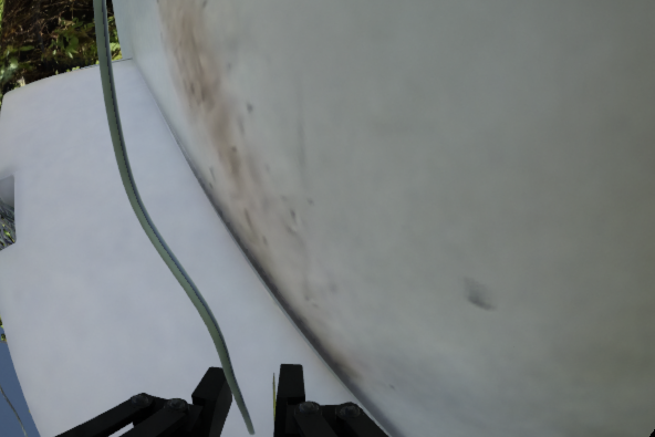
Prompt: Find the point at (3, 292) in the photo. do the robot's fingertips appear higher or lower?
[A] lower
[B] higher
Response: A

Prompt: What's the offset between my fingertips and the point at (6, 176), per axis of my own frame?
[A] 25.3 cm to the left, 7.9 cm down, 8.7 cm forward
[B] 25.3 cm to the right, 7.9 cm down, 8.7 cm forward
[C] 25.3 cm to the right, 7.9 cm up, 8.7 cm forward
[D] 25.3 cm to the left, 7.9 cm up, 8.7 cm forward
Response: D

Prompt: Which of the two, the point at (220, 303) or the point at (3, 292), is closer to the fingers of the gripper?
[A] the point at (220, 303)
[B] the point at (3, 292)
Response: A

